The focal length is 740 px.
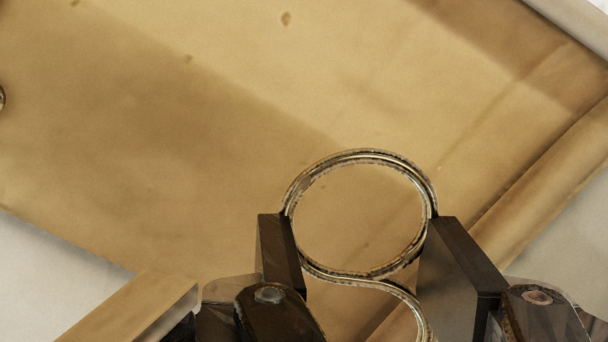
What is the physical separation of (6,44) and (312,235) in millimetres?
121

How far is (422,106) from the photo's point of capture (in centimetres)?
24.2

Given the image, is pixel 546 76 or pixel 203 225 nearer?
pixel 546 76

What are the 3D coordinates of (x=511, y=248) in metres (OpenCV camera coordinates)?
(0.069, 0.026, 0.254)

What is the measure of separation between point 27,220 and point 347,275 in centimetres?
13.1

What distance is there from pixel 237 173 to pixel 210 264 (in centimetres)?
3.9

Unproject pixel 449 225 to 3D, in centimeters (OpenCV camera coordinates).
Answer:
(3.2, 1.2, 16.5)

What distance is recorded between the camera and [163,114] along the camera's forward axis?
0.237 m

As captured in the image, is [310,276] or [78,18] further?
[310,276]

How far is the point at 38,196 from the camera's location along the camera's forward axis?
248mm

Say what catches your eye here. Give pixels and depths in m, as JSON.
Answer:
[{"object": "metal hook", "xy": [411, 252], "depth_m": 0.172}]

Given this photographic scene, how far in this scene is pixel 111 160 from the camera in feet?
0.800

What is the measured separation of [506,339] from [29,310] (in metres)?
0.151

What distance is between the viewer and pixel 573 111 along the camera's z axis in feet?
0.800

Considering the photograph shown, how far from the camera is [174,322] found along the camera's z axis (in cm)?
11.3

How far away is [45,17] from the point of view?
0.218 m

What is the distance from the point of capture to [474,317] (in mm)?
138

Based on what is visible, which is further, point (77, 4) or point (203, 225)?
point (203, 225)
